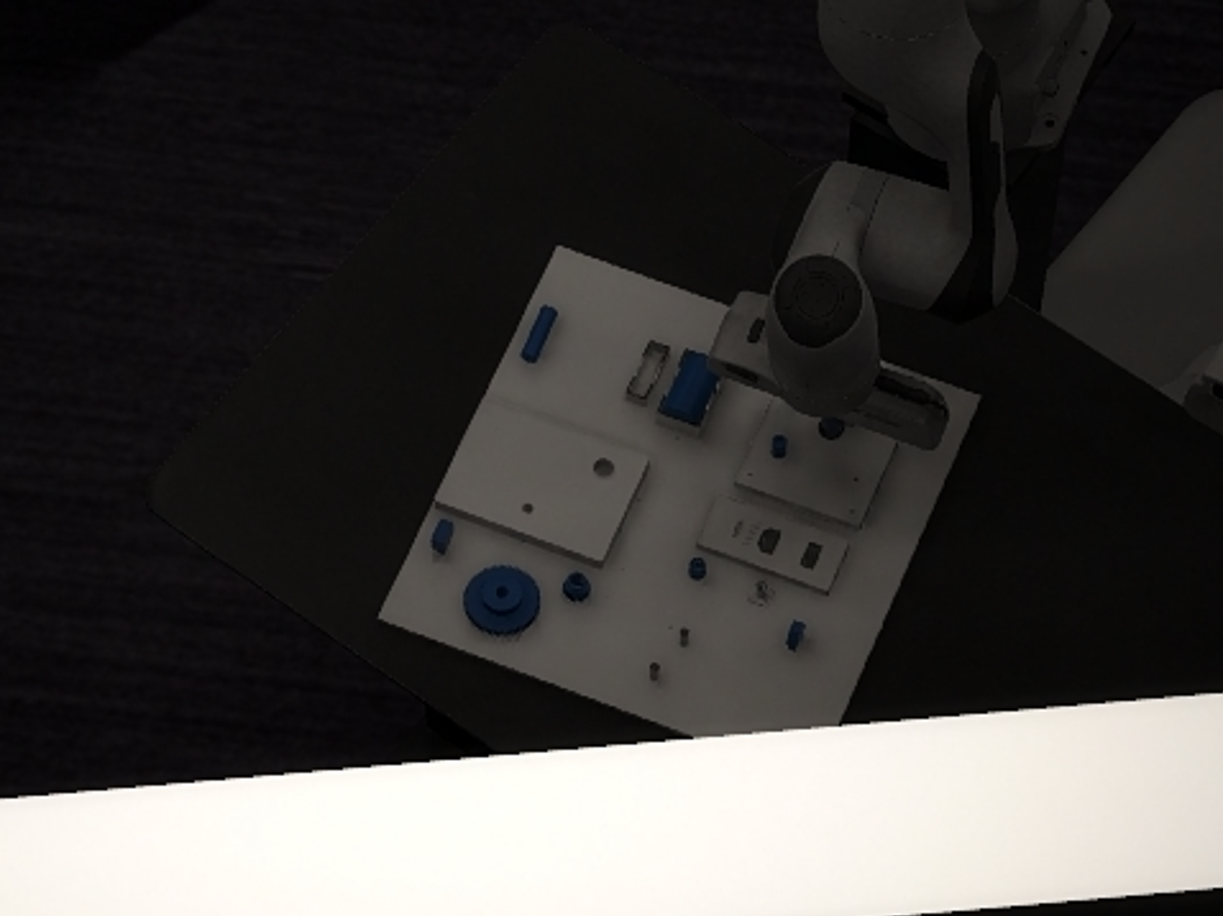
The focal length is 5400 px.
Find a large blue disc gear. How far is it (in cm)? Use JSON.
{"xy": [500, 594], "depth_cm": 443.3}
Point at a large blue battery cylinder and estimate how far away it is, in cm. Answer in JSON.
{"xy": [689, 395], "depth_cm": 448.5}
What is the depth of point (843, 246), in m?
4.198
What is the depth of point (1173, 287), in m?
5.164
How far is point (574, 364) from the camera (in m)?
4.539
